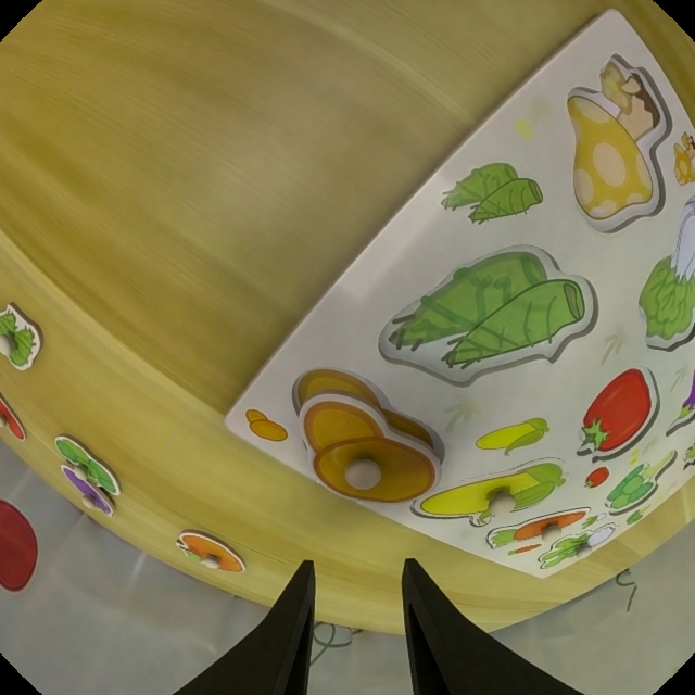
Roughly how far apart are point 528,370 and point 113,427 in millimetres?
204

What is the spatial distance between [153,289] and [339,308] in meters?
0.071

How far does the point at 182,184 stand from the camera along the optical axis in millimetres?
84

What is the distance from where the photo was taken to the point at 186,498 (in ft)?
0.551

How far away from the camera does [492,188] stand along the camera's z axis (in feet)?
0.242

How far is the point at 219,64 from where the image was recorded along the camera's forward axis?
0.065 meters

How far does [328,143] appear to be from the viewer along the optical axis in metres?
0.078

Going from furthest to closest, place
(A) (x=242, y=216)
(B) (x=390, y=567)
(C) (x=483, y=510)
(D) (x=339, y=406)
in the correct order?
(B) (x=390, y=567)
(C) (x=483, y=510)
(D) (x=339, y=406)
(A) (x=242, y=216)

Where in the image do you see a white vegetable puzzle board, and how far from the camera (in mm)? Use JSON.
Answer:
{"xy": [556, 203], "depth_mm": 73}

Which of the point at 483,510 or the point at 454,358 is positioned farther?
the point at 483,510

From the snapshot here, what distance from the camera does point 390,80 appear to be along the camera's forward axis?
67mm

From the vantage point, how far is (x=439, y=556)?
7.22 inches

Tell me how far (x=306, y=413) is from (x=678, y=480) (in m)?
0.278

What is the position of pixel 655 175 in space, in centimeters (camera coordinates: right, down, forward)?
(11.0, -6.2, 6.3)

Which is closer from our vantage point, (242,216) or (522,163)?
(522,163)

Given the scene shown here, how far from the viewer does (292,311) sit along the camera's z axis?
10.3 cm

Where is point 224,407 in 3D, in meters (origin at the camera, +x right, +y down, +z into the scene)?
(-0.052, 0.025, 0.126)

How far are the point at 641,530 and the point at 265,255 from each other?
1.340 ft
